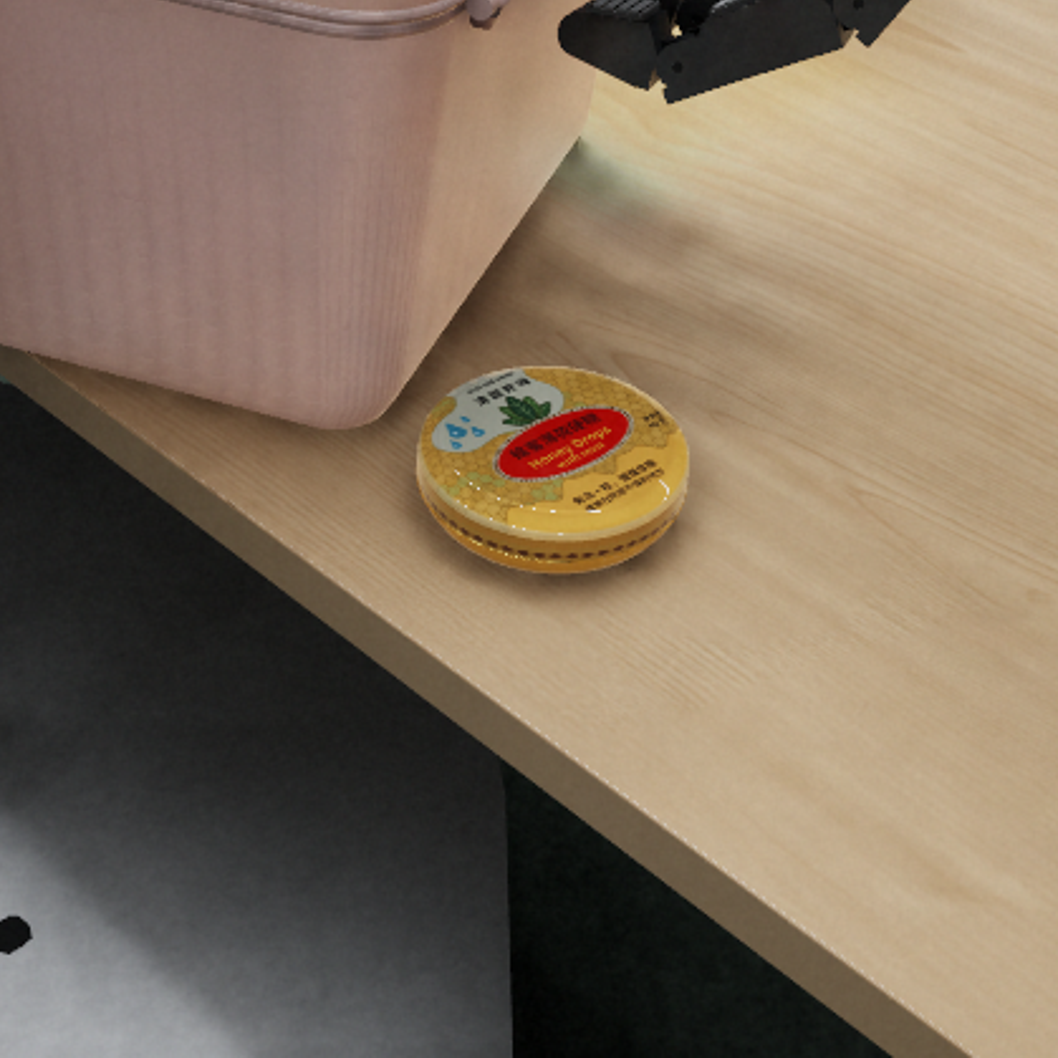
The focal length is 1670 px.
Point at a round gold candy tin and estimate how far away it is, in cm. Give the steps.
Position in the image: (584, 473)
Opposite edges: (417, 469), (689, 469)
Apparent span = 689 - 417 = 272 px
Physical span ≈ 7.1 cm
Depth = focal length · physical span / apparent span = 1670 · 7.1 / 272 = 43.6 cm
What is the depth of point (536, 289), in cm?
53.2
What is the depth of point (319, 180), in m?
0.41
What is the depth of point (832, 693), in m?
0.41
